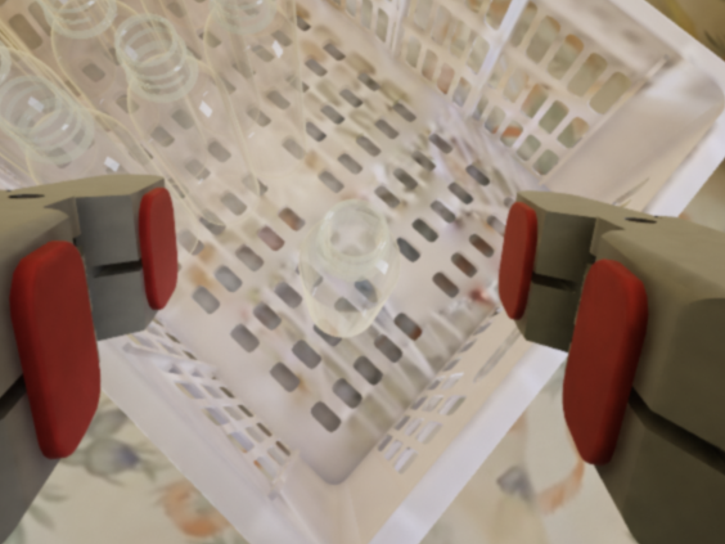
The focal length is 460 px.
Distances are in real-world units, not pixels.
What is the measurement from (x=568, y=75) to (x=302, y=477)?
29.9 centimetres

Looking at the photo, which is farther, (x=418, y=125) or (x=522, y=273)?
(x=418, y=125)

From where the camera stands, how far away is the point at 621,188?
30.1 cm

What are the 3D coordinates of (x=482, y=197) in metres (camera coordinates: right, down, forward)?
(0.100, -0.062, 0.384)

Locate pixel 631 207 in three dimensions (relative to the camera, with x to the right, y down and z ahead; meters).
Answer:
(0.138, -0.033, 0.235)

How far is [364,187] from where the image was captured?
37.9 cm

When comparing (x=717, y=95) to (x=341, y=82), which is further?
(x=341, y=82)

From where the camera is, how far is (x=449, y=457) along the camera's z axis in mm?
182

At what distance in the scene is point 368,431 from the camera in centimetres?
33.0

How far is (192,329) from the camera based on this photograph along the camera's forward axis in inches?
13.37

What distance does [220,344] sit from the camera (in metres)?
0.338

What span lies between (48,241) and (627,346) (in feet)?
0.277

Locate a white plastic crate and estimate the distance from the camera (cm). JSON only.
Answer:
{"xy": [310, 536], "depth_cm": 17.8}

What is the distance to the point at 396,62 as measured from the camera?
41.1 centimetres

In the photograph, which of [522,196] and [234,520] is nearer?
[522,196]

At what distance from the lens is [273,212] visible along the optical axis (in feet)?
1.205

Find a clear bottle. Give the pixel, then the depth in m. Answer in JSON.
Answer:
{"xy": [341, 270], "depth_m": 0.205}

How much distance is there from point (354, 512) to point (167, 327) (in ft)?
0.630

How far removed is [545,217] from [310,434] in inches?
10.44
